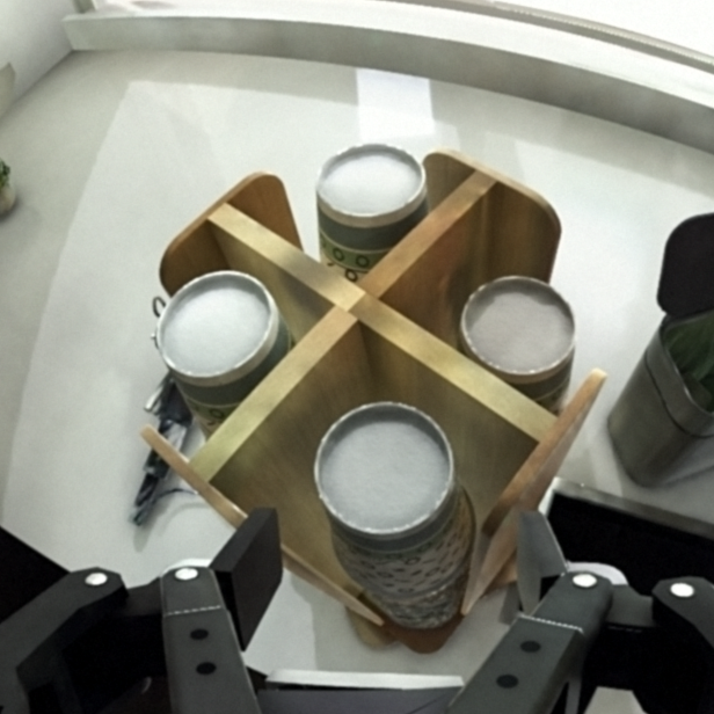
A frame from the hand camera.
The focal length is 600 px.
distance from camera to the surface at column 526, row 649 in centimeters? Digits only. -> 7.6
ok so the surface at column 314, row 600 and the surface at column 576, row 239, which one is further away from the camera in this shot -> surface at column 576, row 239
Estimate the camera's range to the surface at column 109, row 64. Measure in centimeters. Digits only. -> 130.4
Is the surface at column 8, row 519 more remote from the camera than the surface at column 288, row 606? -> yes
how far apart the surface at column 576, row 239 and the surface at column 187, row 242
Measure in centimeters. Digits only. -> 69.1
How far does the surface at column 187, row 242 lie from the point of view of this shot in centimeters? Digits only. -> 31.9
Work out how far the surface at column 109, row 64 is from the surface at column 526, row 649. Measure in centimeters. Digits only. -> 159.0
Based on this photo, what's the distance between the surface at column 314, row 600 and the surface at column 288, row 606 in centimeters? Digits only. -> 3.3
